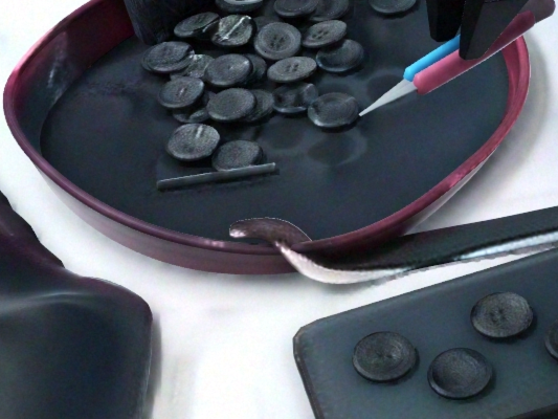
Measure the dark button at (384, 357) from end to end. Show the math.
Real span: about 2.5 cm
Endpoints: (351, 357), (415, 357)
Span in pixels = 415 - 351 = 64 px
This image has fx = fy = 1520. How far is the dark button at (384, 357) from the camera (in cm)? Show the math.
Depth = focal length * real span / span in pixels = 1520 * 2.5 / 64 = 59.4 cm
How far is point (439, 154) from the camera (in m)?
0.697
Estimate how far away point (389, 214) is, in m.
0.673
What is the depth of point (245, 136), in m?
0.730
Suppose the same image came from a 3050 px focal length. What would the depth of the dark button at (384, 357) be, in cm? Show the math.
Depth = focal length * real span / span in pixels = 3050 * 2.5 / 64 = 119.1 cm
